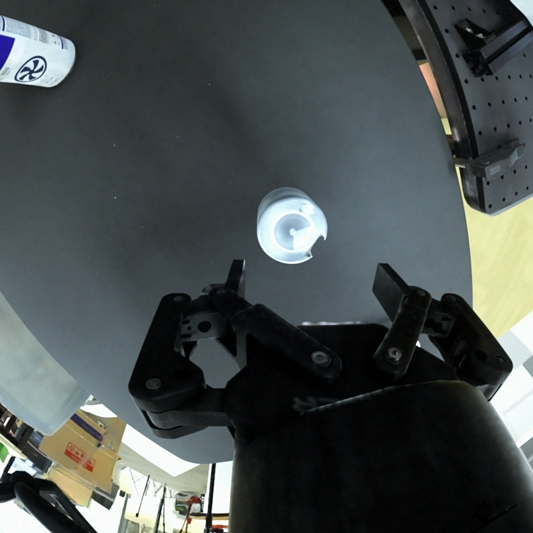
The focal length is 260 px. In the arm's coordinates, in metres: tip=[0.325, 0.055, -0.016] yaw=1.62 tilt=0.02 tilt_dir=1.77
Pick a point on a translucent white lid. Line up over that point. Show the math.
Translucent white lid: at (299, 217)
Where the gripper would land: (300, 241)
Error right in the picture ≈ -0.002 m
Error up in the picture ≈ 0.021 m
Picture right, in the arm's axes = (cos(yaw), sin(yaw)) = (cos(1.62), sin(1.62)) = (-0.049, 0.999)
Picture up, in the arm's axes = (-sin(yaw), cos(yaw)) = (-0.999, -0.049)
Move = error right × picture right + error up × picture up = -0.002 × (-0.049, 0.999) + 0.021 × (-0.999, -0.049) = (-0.021, -0.003) m
New position = tip + move = (0.325, 0.055) + (-0.021, -0.003) = (0.304, 0.052) m
Length of the move = √((-0.021)² + (-0.003)²) = 0.021 m
Already lined up (within 0.02 m)? 0.021 ≥ 0.02, so no
